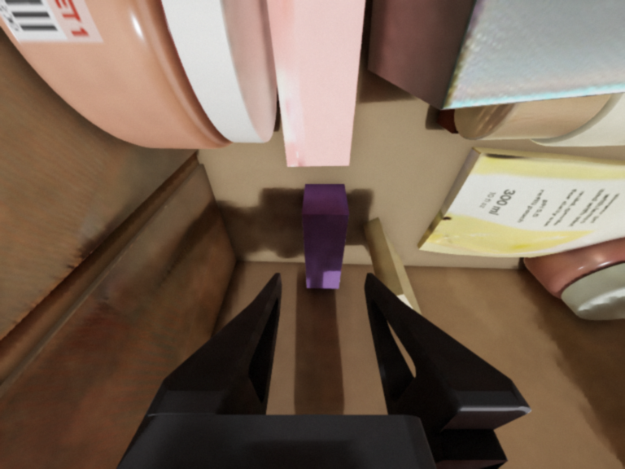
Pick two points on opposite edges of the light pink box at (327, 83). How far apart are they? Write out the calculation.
Actual size ≈ 4.5 cm
Edges: (276, 83), (357, 83)
Size in pixels = 357 - 276 = 81 px
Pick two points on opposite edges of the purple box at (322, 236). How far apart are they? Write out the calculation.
Actual size ≈ 3.7 cm
Edges: (303, 236), (345, 236)
Size in pixels = 345 - 303 = 42 px
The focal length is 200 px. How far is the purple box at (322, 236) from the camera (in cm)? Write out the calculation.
Depth = focal length × actual size / size in pixels = 200 × 3.7 / 42 = 17.6 cm
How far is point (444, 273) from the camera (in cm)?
26.4
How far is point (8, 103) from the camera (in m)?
0.066
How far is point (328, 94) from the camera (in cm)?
11.6
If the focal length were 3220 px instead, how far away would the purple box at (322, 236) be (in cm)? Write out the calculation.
Depth = focal length × actual size / size in pixels = 3220 × 3.7 / 42 = 283.7 cm
